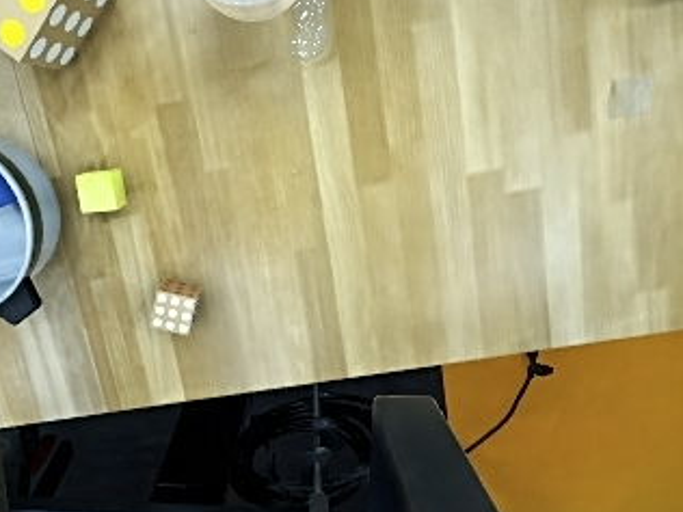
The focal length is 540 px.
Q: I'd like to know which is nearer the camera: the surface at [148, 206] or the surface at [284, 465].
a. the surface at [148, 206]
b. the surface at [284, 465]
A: a
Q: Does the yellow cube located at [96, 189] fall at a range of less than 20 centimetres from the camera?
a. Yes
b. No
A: b
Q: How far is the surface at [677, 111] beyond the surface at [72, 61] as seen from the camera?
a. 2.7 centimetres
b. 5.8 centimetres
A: b
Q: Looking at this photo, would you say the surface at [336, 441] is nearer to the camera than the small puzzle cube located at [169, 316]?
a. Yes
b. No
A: b
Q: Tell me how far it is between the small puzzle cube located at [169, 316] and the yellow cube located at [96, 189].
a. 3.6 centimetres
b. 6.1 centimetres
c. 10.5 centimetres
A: c
